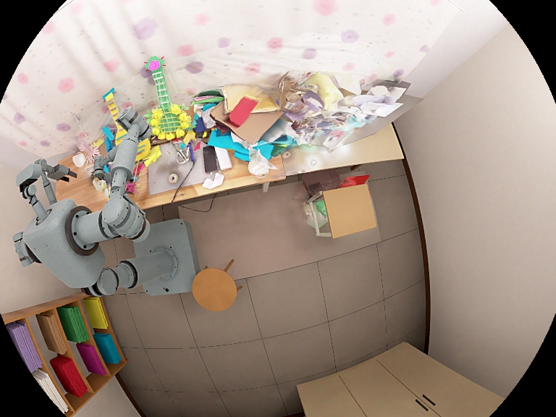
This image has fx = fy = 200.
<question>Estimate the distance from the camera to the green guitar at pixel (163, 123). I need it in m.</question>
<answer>Approximately 0.981 m</answer>
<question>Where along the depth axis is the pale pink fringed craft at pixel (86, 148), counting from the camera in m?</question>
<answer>Approximately 0.924 m</answer>
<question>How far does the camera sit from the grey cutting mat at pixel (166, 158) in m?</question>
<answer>Approximately 1.068 m</answer>
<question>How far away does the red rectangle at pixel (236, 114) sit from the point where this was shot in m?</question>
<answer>Approximately 1.011 m</answer>
